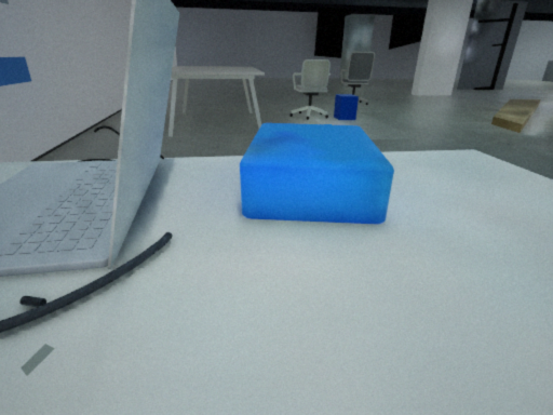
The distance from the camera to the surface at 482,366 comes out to 24.1 centimeters.
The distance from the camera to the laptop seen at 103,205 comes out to 45.5 centimeters.
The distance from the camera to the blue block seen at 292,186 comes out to 42.4 centimeters.
